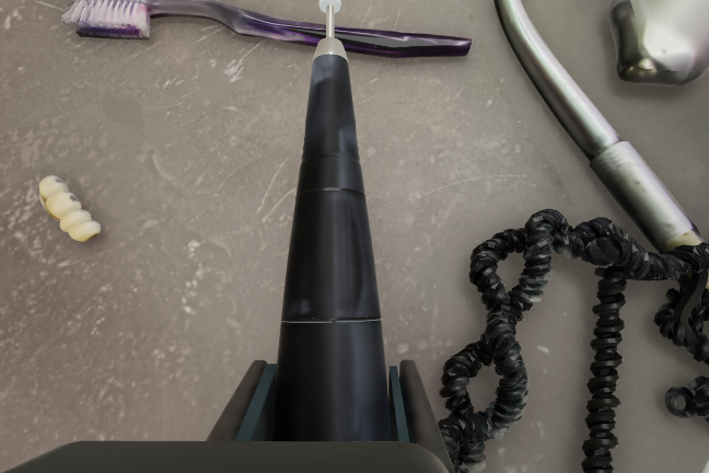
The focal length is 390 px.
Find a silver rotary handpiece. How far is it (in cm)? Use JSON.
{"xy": [574, 115], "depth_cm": 17.5}
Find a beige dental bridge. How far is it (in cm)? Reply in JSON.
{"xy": [58, 191], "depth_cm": 17.0}
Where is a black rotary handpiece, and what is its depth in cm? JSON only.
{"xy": [315, 310], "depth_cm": 9.0}
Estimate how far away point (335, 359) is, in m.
0.087
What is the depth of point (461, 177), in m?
0.181
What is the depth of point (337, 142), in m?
0.102
